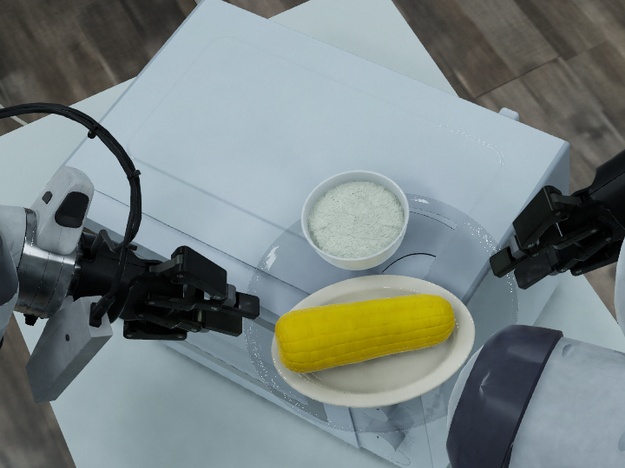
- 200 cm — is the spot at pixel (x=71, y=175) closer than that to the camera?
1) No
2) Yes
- 2) Yes
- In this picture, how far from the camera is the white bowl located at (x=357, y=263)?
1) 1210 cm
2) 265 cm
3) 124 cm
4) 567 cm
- 3) 124 cm
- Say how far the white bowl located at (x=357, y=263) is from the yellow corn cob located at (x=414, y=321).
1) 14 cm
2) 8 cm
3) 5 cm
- 2) 8 cm
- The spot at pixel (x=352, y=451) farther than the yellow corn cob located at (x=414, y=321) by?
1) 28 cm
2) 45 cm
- 1) 28 cm
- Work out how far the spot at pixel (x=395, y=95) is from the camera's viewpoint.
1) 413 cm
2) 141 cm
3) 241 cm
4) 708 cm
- 2) 141 cm
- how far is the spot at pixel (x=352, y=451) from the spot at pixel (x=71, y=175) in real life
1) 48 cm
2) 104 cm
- 1) 48 cm
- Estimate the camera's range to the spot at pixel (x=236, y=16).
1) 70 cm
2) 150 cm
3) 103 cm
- 2) 150 cm
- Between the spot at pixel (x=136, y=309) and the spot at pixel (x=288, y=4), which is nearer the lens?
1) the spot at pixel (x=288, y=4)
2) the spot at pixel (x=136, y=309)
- 2) the spot at pixel (x=136, y=309)
